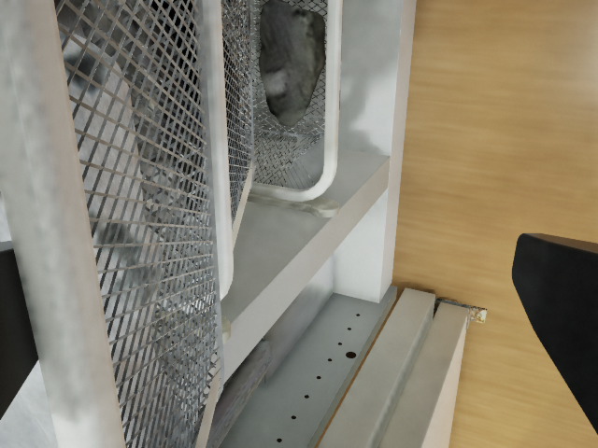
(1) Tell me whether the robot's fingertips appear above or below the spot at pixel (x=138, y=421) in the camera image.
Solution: above
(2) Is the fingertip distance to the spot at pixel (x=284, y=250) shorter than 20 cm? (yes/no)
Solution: no
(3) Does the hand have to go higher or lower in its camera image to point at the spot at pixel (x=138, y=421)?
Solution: down
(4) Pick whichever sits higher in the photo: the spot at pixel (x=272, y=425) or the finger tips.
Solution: the finger tips
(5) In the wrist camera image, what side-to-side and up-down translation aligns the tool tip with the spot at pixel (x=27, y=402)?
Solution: left: 7.8 cm and down: 6.5 cm
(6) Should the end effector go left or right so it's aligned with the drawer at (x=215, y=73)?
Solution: left
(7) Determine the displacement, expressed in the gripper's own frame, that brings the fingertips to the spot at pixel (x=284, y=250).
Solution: left: 1.1 cm, down: 16.4 cm and forward: 30.1 cm
